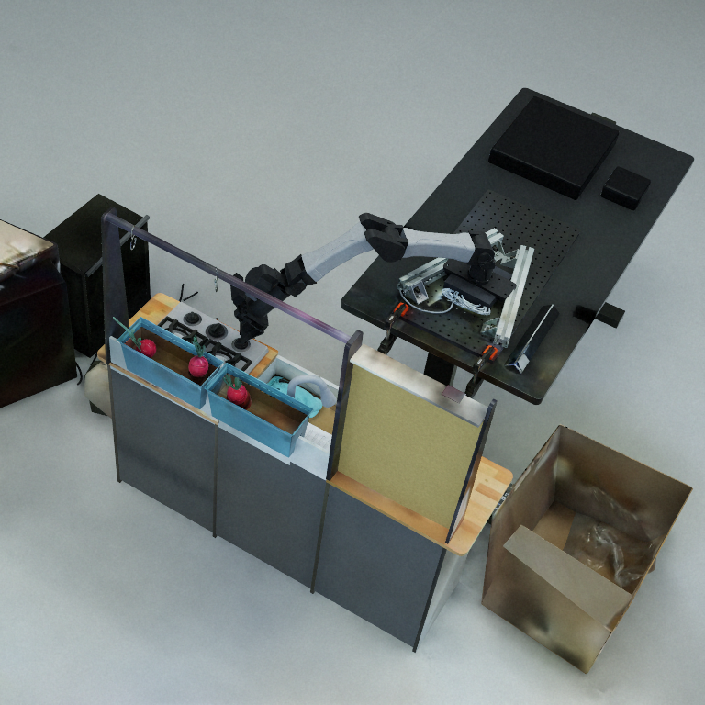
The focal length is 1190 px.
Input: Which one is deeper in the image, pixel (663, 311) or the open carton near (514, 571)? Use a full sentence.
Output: Ranking the open carton near (514, 571) and pixel (663, 311) by depth, the farther comes out as pixel (663, 311).
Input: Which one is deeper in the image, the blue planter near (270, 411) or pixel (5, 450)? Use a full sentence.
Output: Ranking pixel (5, 450) and the blue planter near (270, 411) by depth, the farther comes out as pixel (5, 450).
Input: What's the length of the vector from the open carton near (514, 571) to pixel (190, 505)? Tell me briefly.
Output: Straight-line distance, the open carton near (514, 571) to pixel (190, 505): 0.95m.
